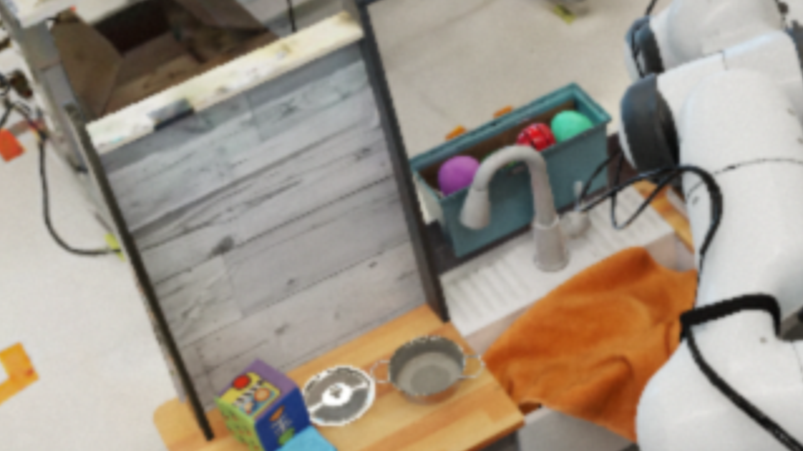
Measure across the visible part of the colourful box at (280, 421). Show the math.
True size ≈ 9.0 cm
Endpoints: (250, 450), (304, 400)
Apparent size = √((304 - 250)² + (450 - 400)²) = 74 px
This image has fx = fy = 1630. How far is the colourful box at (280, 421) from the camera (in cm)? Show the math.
Distance = focal length · true size / apparent size = 1630 · 9.0 / 74 = 198.2 cm
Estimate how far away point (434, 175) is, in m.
2.145
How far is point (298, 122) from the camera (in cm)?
190.0
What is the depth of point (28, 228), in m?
3.302
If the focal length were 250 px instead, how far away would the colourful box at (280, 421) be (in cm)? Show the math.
Distance = focal length · true size / apparent size = 250 · 9.0 / 74 = 30.4 cm
